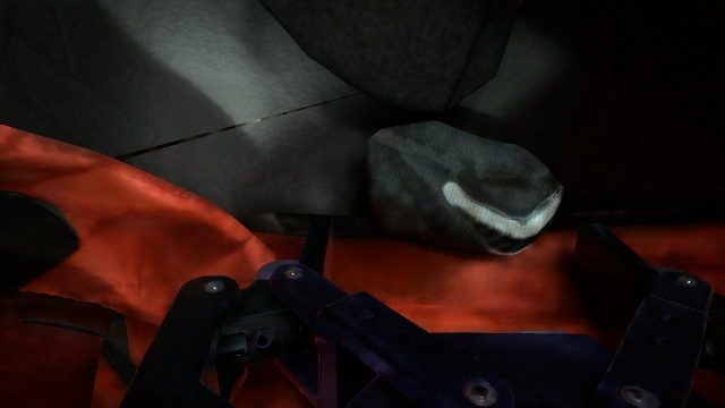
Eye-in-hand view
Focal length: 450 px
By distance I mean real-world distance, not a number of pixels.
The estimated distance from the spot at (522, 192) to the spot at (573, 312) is 1.7 inches.
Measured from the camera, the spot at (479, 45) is 5.6 inches away.
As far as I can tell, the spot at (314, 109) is 6.8 inches from the camera.
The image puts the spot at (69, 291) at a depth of 5.6 inches.
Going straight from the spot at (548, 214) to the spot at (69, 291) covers 6.3 inches.
